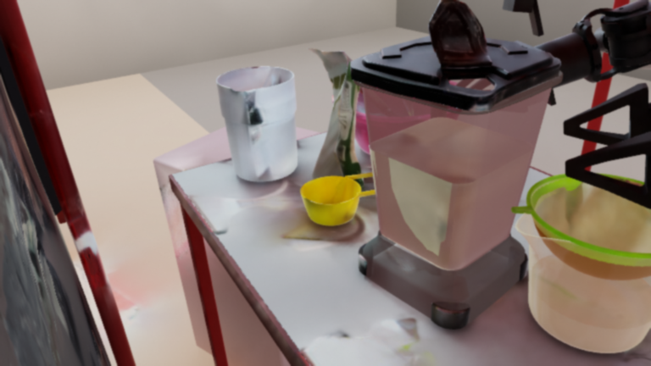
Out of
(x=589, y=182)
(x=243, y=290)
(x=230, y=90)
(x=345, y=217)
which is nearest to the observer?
(x=589, y=182)

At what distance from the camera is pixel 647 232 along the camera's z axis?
1.530 feet

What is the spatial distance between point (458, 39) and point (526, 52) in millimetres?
66

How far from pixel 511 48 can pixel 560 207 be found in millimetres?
168

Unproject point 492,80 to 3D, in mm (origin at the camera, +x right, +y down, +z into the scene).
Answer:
(139, -85, 410)

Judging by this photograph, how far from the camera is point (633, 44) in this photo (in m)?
0.577

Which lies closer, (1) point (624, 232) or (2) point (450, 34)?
(2) point (450, 34)

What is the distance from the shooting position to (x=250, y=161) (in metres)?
0.783

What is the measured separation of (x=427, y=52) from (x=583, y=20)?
248 millimetres

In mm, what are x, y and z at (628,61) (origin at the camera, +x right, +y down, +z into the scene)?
(361, -145, 587)

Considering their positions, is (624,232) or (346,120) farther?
(346,120)

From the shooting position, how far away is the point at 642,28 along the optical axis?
566mm

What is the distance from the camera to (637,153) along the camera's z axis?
1.284ft

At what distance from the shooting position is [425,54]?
47.4 cm

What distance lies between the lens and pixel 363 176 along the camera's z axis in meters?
0.723

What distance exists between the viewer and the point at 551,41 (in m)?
0.601

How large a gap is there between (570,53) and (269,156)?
0.440 meters
